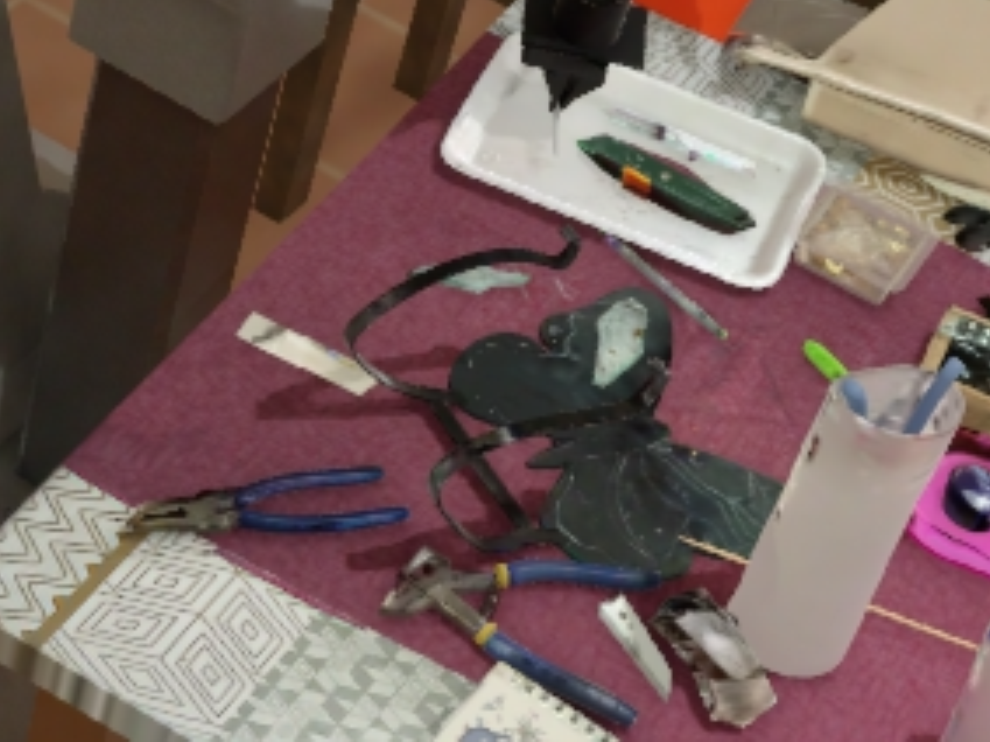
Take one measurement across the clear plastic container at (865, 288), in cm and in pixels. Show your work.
True size ≈ 10.7 cm
Edges: (801, 210), (915, 271)
Size in pixels = √((915 - 801)² + (271 - 210)²) = 129 px
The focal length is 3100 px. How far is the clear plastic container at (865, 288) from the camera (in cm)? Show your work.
Depth = focal length · true size / size in pixels = 3100 · 10.7 / 129 = 257.1 cm
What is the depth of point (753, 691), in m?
2.174
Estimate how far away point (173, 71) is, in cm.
248.8
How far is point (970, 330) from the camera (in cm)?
249.1
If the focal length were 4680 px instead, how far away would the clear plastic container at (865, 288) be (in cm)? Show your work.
Depth = focal length · true size / size in pixels = 4680 · 10.7 / 129 = 388.2 cm
